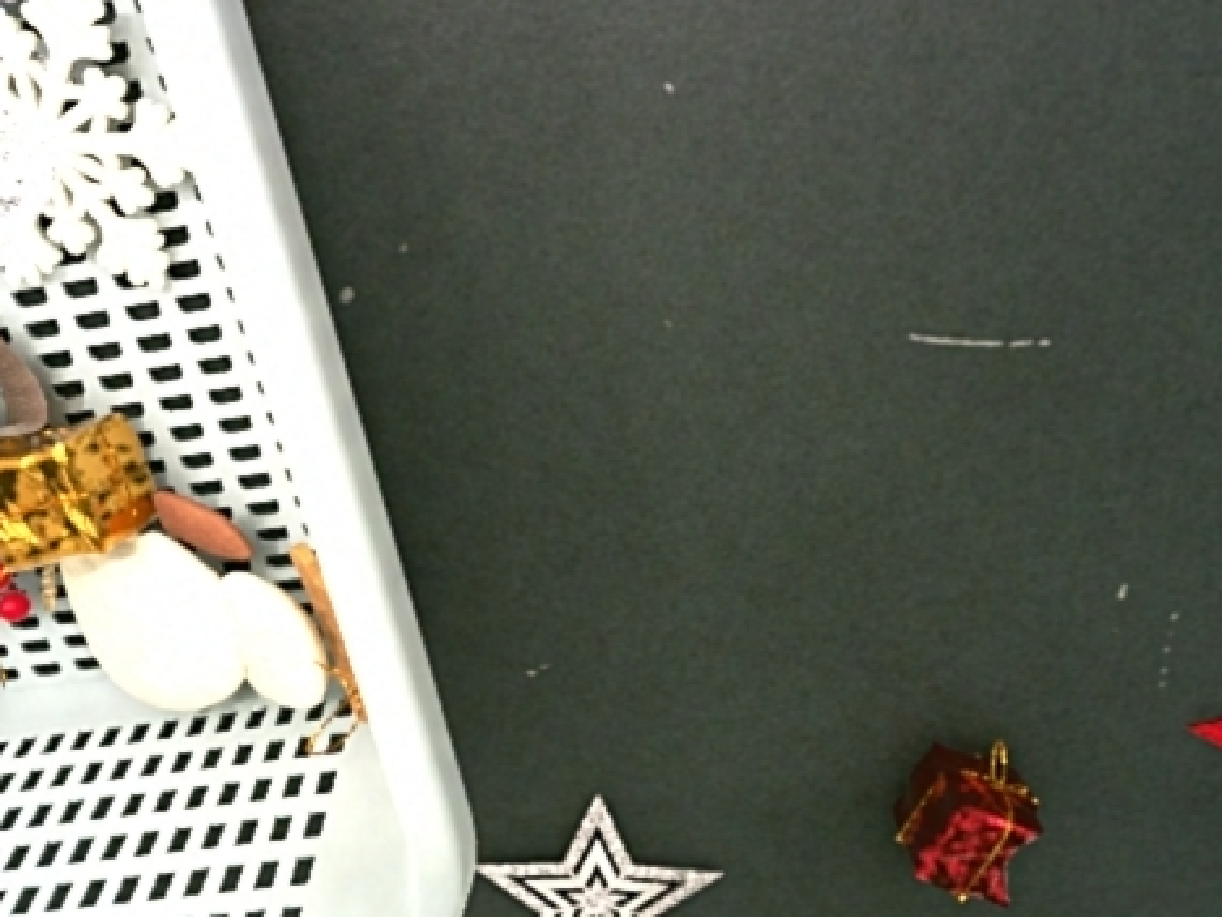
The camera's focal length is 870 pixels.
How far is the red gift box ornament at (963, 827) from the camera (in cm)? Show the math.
Physical size ~ 5.1 cm
Endpoints: (936, 885), (1002, 747)
Size in the image = sqrt((1002 - 936)**2 + (885 - 747)**2) = 153 px
Distance = focal length * physical size / size in the image = 870 * 5.1 / 153 = 29.0 cm
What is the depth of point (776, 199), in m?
0.242
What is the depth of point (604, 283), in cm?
25.2
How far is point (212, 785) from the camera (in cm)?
27.0
